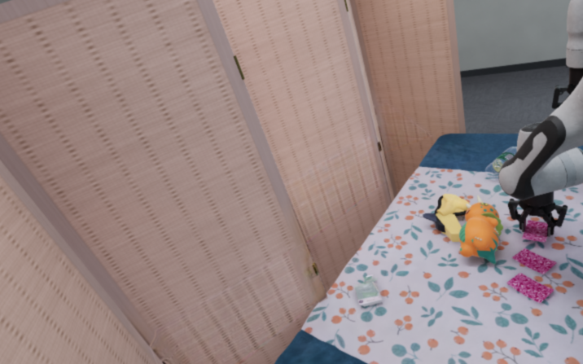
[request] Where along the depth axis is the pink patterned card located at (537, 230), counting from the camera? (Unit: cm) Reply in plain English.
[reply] It's 100.6 centimetres away.
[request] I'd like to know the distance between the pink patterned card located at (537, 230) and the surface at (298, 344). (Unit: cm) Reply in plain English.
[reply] Around 77.0 centimetres, point to point.
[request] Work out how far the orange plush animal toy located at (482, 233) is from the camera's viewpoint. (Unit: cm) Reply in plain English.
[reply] Close to 96.7 centimetres.
